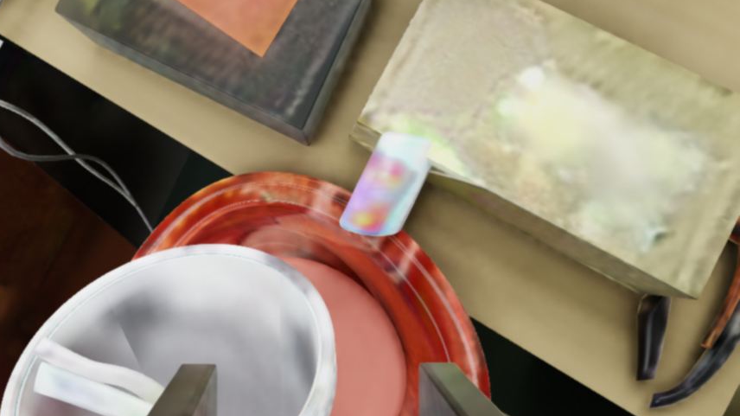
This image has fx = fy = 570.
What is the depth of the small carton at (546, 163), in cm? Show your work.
Physical span ≈ 16.0 cm
Opposite edges: (377, 83), (724, 247)
Apparent span = √((724 - 377)² + (247 - 83)²) = 384 px
Depth = focal length × physical span / apparent span = 570 × 16.0 / 384 = 23.8 cm
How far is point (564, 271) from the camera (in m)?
0.280
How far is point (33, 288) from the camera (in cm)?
106.8
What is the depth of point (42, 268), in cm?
107.1
